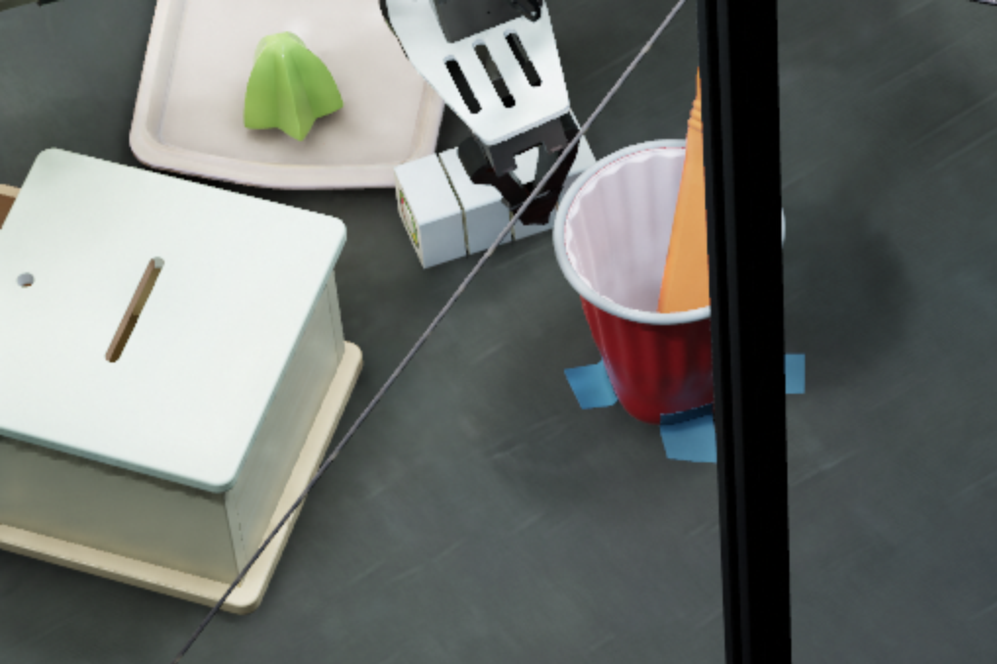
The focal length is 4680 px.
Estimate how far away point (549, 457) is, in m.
2.16
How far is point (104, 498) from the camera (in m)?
2.09
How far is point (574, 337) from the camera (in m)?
2.20
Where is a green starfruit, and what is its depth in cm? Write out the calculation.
Position in the image: (300, 98)
Endpoints: (250, 76), (340, 96)
Size in the image = √((340 − 250)² + (96 − 76)²) = 92 px
True size ≈ 4.6 cm
Depth = focal length × true size / size in the image = 4680 × 4.6 / 92 = 234.0 cm
